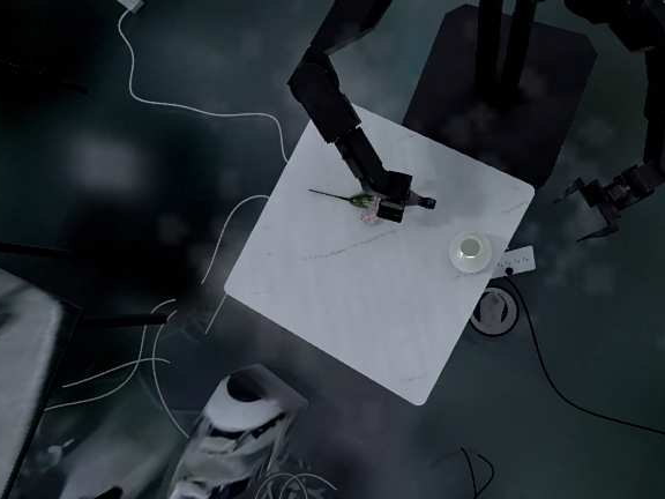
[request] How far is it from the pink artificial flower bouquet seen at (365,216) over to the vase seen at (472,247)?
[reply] ~0.32 m
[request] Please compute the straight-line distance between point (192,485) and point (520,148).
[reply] ~1.78 m
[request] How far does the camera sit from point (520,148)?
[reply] ~1.78 m
